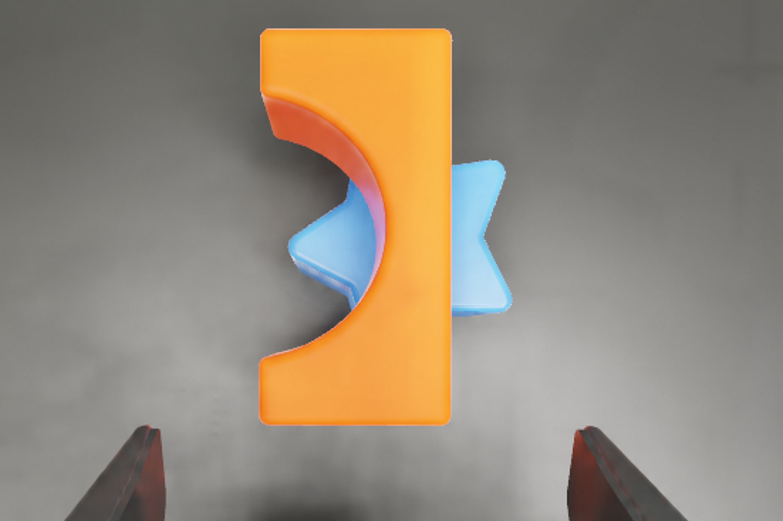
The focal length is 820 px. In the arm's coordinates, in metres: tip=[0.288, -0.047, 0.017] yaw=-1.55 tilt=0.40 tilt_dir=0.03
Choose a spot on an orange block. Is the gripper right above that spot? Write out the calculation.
Orange block: at (401, 154)
Spot straight below the gripper: (352, 407)
Error right in the image ≈ 0.006 m
Error up in the image ≈ 0.045 m
Image right, in the arm's axes = (cos(yaw), sin(yaw)) = (cos(-1.55), sin(-1.55)) = (0.021, -1.000)
Image up, in the arm's axes = (-sin(yaw), cos(yaw)) = (1.000, 0.021)
Move = error right · image right + error up · image up = 0.006 · (0.021, -1.000) + 0.045 · (1.000, 0.021) = (0.045, -0.005) m
Goal = tip + move = (0.288, -0.047) + (0.045, -0.005) = (0.333, -0.052) m
Distance to move = √(0.045² + (-0.005)²) = 0.045 m
Lined up (within 0.02 m)? 0.045 ≥ 0.02, so no
